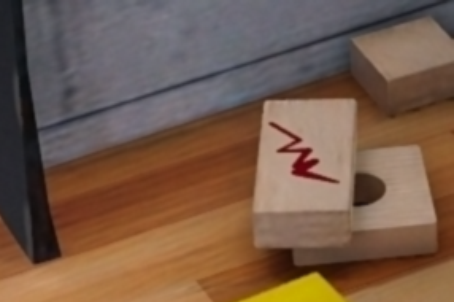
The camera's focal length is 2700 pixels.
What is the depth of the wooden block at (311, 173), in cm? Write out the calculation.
Real span: about 3.0 cm
Edges: (255, 173), (355, 173)
Apparent span = 355 - 255 = 100 px
Distance from the camera = focal length * real span / apparent span = 2700 * 3.0 / 100 = 81.0 cm
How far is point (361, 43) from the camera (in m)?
0.89
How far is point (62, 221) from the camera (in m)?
0.86
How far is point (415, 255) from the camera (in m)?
0.82
